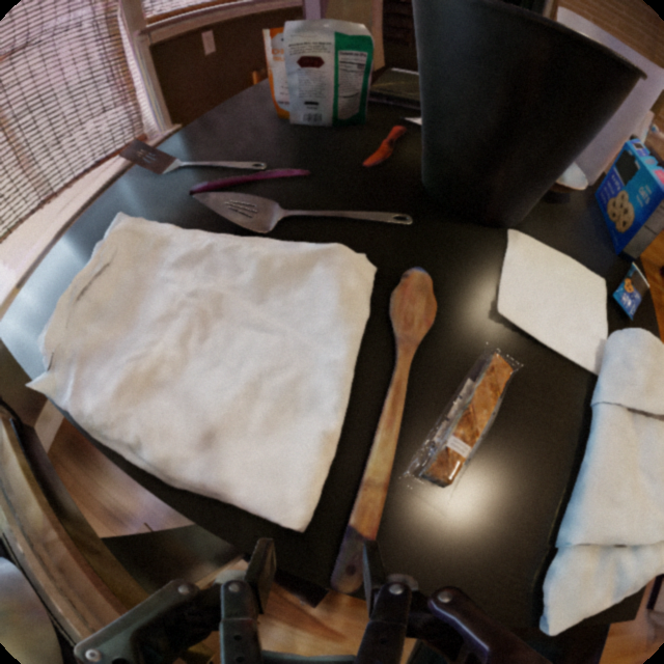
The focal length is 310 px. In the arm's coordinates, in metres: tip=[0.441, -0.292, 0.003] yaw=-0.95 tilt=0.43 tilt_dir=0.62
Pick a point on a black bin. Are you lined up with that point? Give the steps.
Black bin: at (544, 86)
Going straight down, the gripper lands at: (323, 530)
Gap right in the picture ≈ 0.183 m
Gap up in the picture ≈ 0.291 m
Picture right, in the arm's axes = (cos(yaw), sin(yaw)) = (cos(-0.95), sin(-0.95)) = (0.582, -0.813)
Picture up, in the arm's axes = (-sin(yaw), cos(yaw)) = (0.813, 0.582)
Move = gap right * picture right + gap up * picture up = 0.183 * (0.582, -0.813) + 0.291 * (0.813, 0.582) = (0.343, 0.021) m
Target = tip + move = (0.441, -0.292) + (0.343, 0.021) = (0.784, -0.271) m
Distance to move = sqrt(0.343^2 + 0.021^2) = 0.344 m
Lined up (within 0.02 m)? 0.344 >= 0.02, so no
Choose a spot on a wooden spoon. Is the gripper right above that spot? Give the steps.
Wooden spoon: at (411, 294)
Going straight down, the gripper lands at: (323, 530)
Gap right in the picture ≈ 0.085 m
Gap up in the picture ≈ 0.210 m
Picture right, in the arm's axes = (cos(yaw), sin(yaw)) = (cos(-0.95), sin(-0.95)) = (0.582, -0.813)
Picture up, in the arm's axes = (-sin(yaw), cos(yaw)) = (0.813, 0.582)
Move = gap right * picture right + gap up * picture up = 0.085 * (0.582, -0.813) + 0.210 * (0.813, 0.582) = (0.220, 0.053) m
Target = tip + move = (0.441, -0.292) + (0.220, 0.053) = (0.661, -0.239) m
Distance to move = sqrt(0.220^2 + 0.053^2) = 0.226 m
Lined up (within 0.02 m)? 0.226 >= 0.02, so no
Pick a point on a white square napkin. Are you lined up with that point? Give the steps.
White square napkin: at (541, 303)
Going straight down, the gripper lands at: (323, 530)
Gap right in the picture ≈ 0.245 m
Gap up in the picture ≈ 0.206 m
Picture right, in the arm's axes = (cos(yaw), sin(yaw)) = (cos(-0.95), sin(-0.95)) = (0.582, -0.813)
Picture up, in the arm's axes = (-sin(yaw), cos(yaw)) = (0.813, 0.582)
Move = gap right * picture right + gap up * picture up = 0.245 * (0.582, -0.813) + 0.206 * (0.813, 0.582) = (0.310, -0.079) m
Target = tip + move = (0.441, -0.292) + (0.310, -0.079) = (0.751, -0.371) m
Distance to move = sqrt(0.310^2 + (-0.079)^2) = 0.320 m
Lined up (within 0.02 m)? 0.320 >= 0.02, so no
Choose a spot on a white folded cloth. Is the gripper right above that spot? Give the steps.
White folded cloth: at (240, 330)
Going straight down, the gripper lands at: (323, 530)
Gap right in the picture ≈ -0.077 m
Gap up in the picture ≈ 0.168 m
Picture right, in the arm's axes = (cos(yaw), sin(yaw)) = (cos(-0.95), sin(-0.95)) = (0.582, -0.813)
Picture up, in the arm's axes = (-sin(yaw), cos(yaw)) = (0.813, 0.582)
Move = gap right * picture right + gap up * picture up = -0.077 * (0.582, -0.813) + 0.168 * (0.813, 0.582) = (0.092, 0.160) m
Target = tip + move = (0.441, -0.292) + (0.092, 0.160) = (0.533, -0.132) m
Distance to move = sqrt(0.092^2 + 0.160^2) = 0.185 m
Lined up (within 0.02 m)? 0.185 >= 0.02, so no
